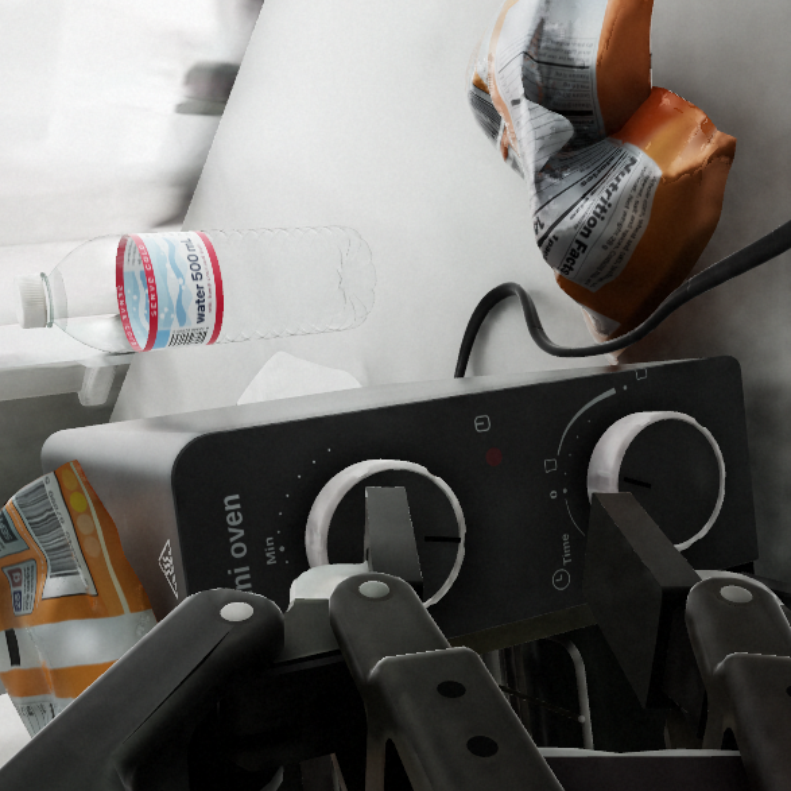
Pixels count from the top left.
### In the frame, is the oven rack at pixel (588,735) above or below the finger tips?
Below.

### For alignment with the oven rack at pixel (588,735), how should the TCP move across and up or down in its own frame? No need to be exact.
5 cm to the right and 11 cm down.

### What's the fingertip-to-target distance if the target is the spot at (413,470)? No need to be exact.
6 cm.

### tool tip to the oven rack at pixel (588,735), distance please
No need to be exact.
15 cm.

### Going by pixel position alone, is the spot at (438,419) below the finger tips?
No.

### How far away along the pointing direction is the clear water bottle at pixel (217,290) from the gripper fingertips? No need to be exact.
32 cm.

